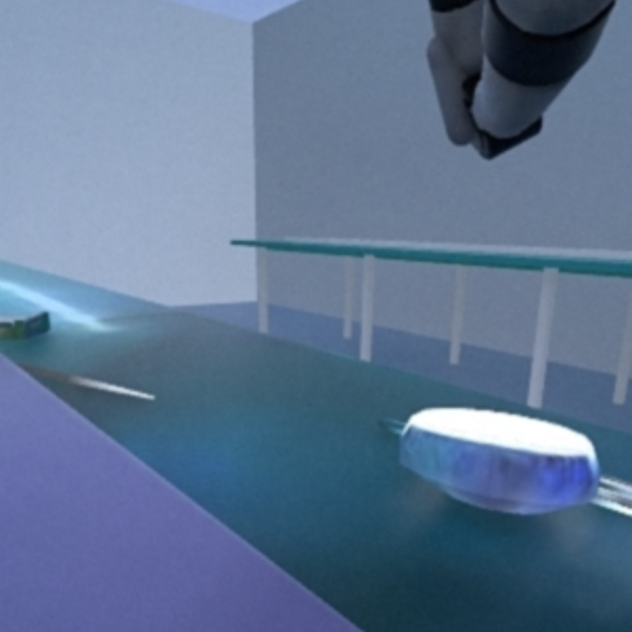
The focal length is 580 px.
<question>The spot at pixel x=503, y=126 from the round puck at x=545, y=469, distance? Round it.</question>
<answer>My estimate is 50 cm.</answer>
<question>The silver tweezers at x=622, y=499 from the spot at pixel x=587, y=13, distance? Round it.</question>
<answer>My estimate is 35 cm.</answer>
<question>The spot at pixel x=13, y=337 from the spot at pixel x=520, y=463, distance? Round it.</question>
<answer>My estimate is 38 cm.</answer>
